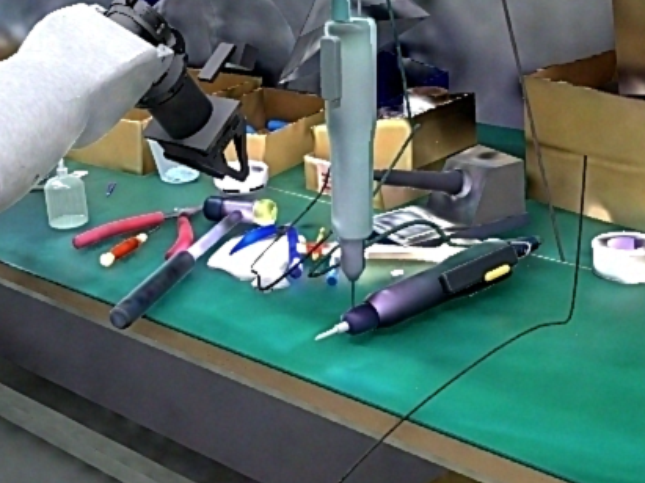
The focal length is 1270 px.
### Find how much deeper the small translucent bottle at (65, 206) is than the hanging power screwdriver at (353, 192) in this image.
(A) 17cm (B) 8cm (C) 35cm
C

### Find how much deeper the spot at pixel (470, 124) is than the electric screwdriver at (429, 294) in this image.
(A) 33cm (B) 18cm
A

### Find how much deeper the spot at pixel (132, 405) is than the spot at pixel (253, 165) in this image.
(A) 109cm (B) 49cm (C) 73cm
A

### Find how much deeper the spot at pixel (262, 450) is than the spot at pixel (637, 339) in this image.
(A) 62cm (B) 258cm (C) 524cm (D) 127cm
D

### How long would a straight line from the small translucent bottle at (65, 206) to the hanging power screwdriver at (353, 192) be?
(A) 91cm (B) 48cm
B

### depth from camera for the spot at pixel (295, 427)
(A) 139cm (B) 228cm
B

